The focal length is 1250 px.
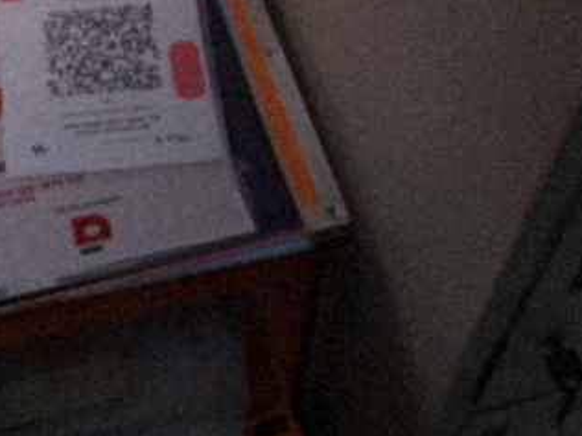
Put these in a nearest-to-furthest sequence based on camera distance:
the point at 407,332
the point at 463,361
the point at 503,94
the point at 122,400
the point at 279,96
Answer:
the point at 503,94, the point at 463,361, the point at 407,332, the point at 279,96, the point at 122,400

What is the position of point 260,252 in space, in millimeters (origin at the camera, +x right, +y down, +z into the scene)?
(-20, 23, 832)

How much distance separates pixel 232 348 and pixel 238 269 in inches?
6.62

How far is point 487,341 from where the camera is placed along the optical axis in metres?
0.741

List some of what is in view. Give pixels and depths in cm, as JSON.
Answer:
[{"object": "papers", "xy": [295, 245], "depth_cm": 83.8}, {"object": "notice", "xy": [91, 67], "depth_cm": 89.6}]

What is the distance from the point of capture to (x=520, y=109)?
23.81 inches

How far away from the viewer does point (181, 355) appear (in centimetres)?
100.8

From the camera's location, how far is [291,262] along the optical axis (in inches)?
34.65

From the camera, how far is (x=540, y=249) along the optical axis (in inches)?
25.88

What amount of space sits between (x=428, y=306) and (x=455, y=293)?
5.4cm

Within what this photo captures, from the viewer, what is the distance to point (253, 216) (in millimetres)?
845

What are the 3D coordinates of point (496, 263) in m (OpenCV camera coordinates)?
(0.110, 0.025, 0.675)

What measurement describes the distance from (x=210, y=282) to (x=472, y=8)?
12.46 inches

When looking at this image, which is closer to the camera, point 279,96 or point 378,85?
point 378,85

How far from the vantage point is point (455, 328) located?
0.756 meters

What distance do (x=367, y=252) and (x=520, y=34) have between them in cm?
32.6

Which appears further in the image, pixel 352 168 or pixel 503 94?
pixel 352 168

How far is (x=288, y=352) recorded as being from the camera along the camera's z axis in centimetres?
104.3
